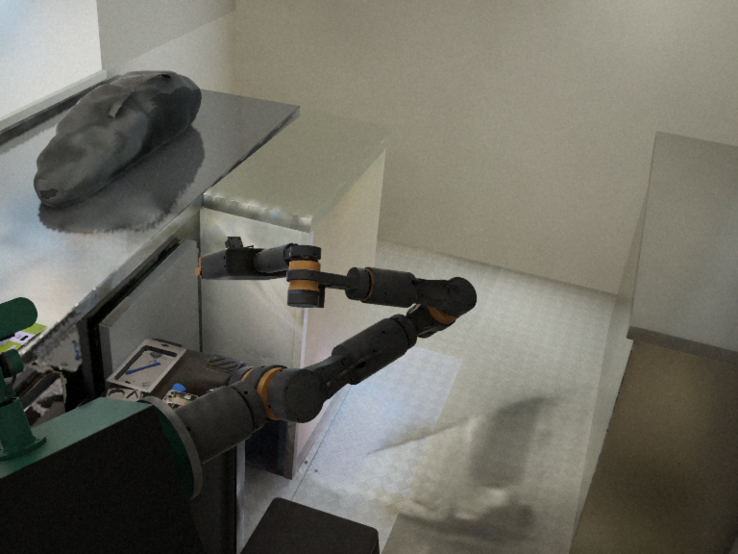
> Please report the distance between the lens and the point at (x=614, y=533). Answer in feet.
7.7 feet
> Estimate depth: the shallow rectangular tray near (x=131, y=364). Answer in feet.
6.8 feet
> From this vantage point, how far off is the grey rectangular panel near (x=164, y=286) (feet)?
7.1 feet
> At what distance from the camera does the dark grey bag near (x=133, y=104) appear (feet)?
7.8 feet
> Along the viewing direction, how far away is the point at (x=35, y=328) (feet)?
5.7 feet
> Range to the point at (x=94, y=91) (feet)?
7.9 feet
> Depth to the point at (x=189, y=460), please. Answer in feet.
4.0 feet
